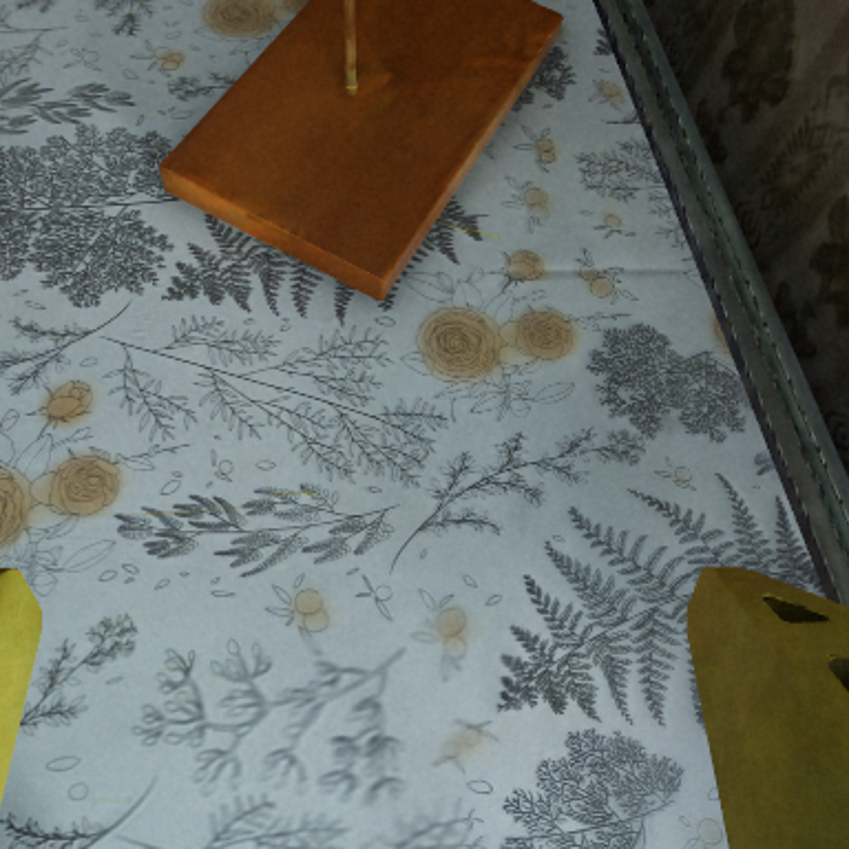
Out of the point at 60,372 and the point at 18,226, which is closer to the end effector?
Pretty sure it's the point at 60,372.
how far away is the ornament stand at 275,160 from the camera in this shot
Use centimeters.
It's about 38.6 cm away.
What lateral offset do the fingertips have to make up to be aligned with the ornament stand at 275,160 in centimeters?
About 6.2 cm left, I think.
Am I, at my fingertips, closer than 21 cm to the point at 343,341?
nope
